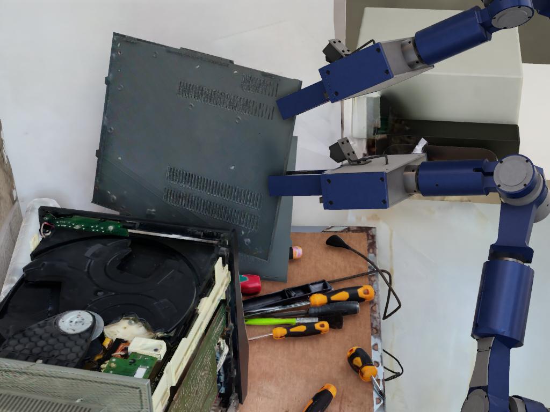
What distance is the spot at (505, 104) from the camera at? Measure in meters.

2.0

What distance separates the spot at (313, 177) from the camera? Measure in meters.

1.3

Checking: how far is the slim orange black screwdriver located at (315, 328) from my camera right now? Measure in meters.

1.7

From the camera, how far is the grey vented side panel located at (149, 111)? Measure in meters.

1.5

